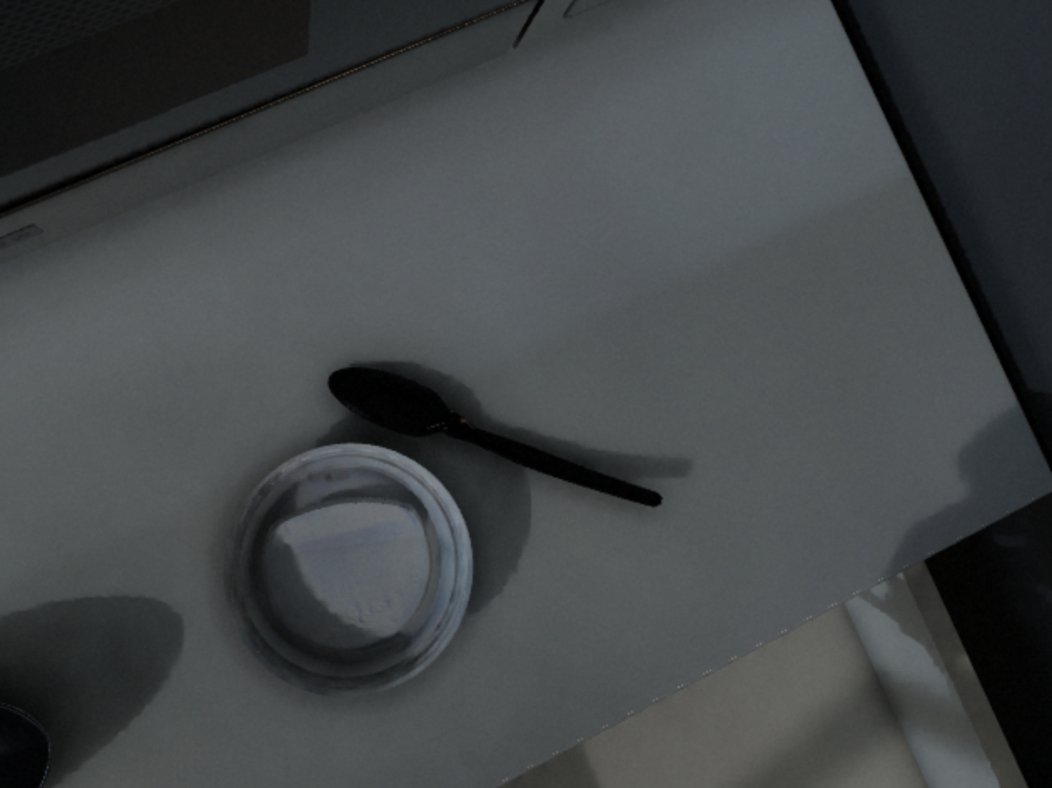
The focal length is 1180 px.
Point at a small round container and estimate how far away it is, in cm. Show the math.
Position in the image: (366, 573)
Endpoints: (348, 444), (348, 697)
Size in pixels = 697 - 444 = 253 px
Physical size ~ 9.4 cm
Distance = focal length * physical size / size in pixels = 1180 * 9.4 / 253 = 43.8 cm
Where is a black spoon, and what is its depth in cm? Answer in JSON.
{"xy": [426, 418], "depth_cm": 45.5}
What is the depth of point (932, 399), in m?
0.499
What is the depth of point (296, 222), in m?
0.465
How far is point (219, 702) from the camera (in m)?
0.445
